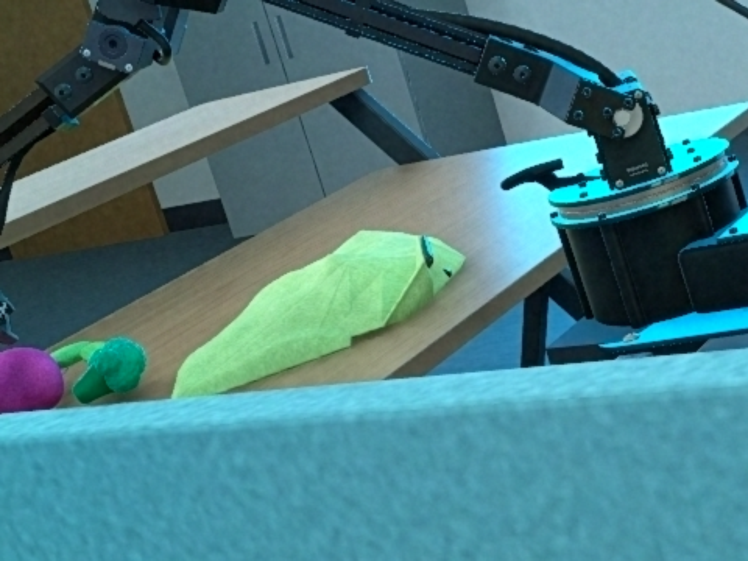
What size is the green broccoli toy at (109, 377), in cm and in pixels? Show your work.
Actual size ≈ 4.4 cm
Edges: (97, 398), (131, 341)
Size in pixels = sqrt((131 - 97)^2 + (398 - 341)^2) = 66 px
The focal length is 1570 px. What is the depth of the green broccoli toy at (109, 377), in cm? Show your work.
Depth = focal length * actual size / size in pixels = 1570 * 4.4 / 66 = 104.7 cm
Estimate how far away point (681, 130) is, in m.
1.376
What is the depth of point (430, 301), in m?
1.055
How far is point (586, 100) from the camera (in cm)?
77.9
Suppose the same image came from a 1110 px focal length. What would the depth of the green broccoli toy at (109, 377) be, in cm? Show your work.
Depth = focal length * actual size / size in pixels = 1110 * 4.4 / 66 = 74.0 cm
